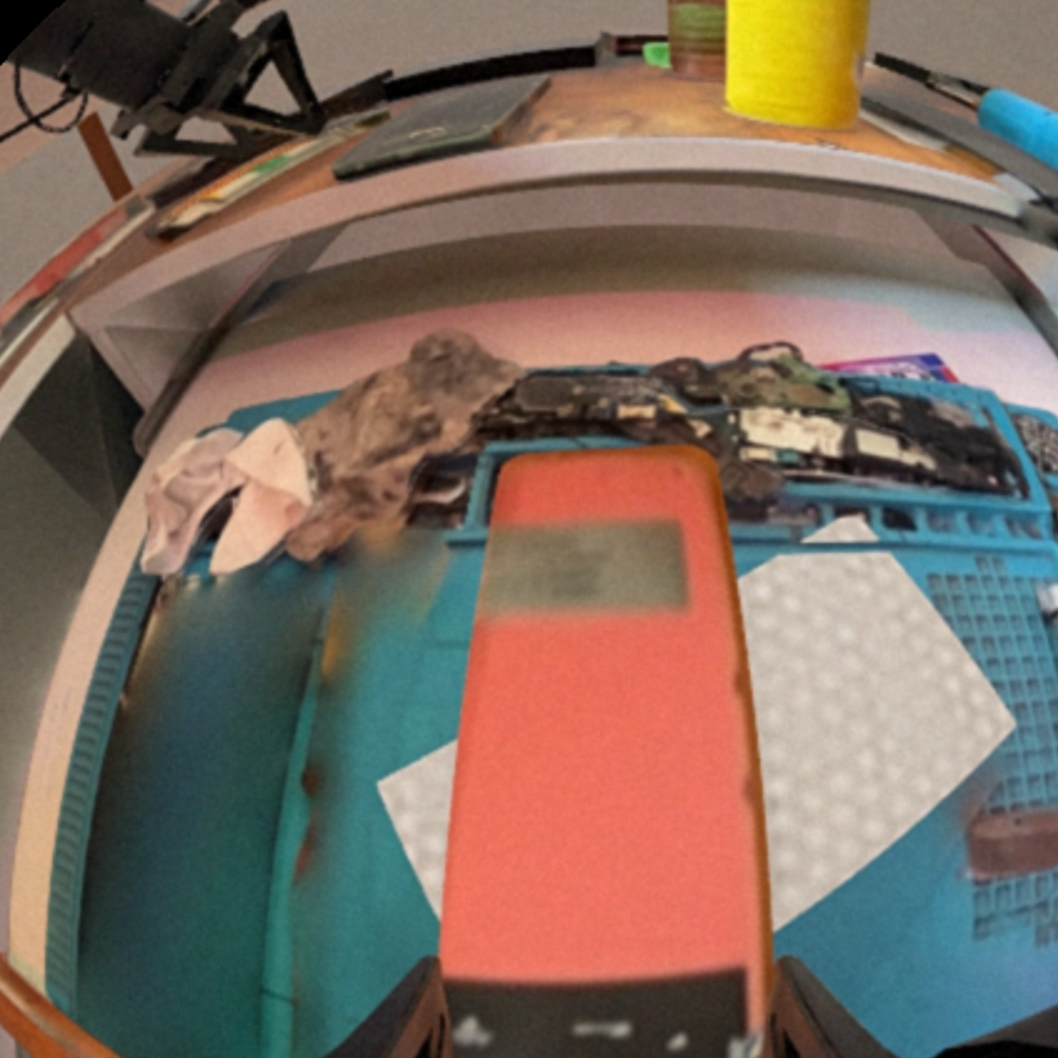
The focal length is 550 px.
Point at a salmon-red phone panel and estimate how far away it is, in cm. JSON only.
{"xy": [636, 879], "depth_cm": 10.4}
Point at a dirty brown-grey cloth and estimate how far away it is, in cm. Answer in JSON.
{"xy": [408, 413], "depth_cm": 20.7}
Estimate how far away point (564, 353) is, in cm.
24.6
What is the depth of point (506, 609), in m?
0.131
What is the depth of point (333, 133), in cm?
21.7
